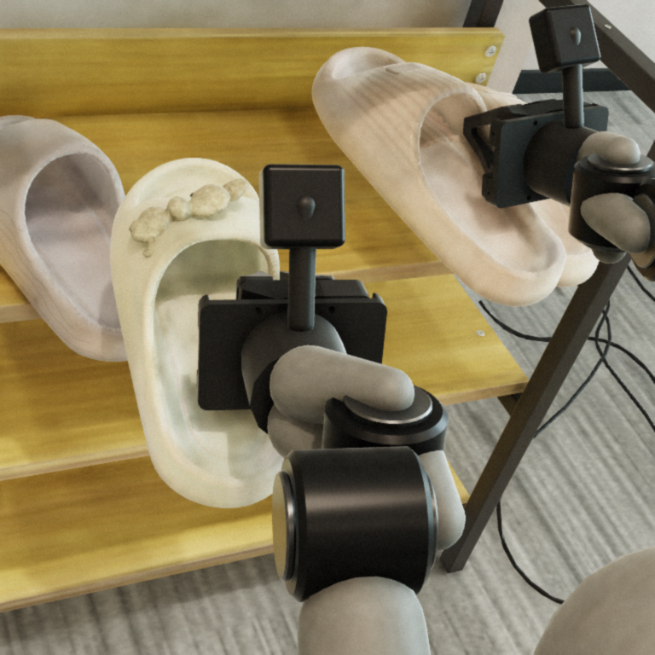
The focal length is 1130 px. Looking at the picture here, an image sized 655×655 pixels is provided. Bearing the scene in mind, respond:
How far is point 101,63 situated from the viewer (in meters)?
0.965

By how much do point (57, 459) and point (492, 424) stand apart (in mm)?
734

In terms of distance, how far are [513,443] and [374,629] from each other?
74.4cm

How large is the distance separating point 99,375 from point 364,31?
1.324 ft

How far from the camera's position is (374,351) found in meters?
0.626

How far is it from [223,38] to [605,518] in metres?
0.814

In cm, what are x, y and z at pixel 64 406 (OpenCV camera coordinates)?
(-23.1, 6.9, 99.3)

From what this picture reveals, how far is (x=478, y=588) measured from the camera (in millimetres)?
1326

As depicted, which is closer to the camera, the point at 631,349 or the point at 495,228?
the point at 495,228

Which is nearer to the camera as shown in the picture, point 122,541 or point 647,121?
point 122,541

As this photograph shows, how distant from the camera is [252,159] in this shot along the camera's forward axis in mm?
1005

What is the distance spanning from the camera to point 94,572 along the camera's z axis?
1.106 metres

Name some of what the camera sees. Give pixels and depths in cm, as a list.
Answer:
- beige slipper (370,106): 87.4 cm

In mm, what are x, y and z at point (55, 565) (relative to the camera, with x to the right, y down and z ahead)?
(-266, 233, 1102)

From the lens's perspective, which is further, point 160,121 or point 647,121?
point 647,121

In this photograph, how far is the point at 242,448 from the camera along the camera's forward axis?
2.096 ft

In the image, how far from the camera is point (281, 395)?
55.3cm

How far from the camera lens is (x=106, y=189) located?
33.98 inches
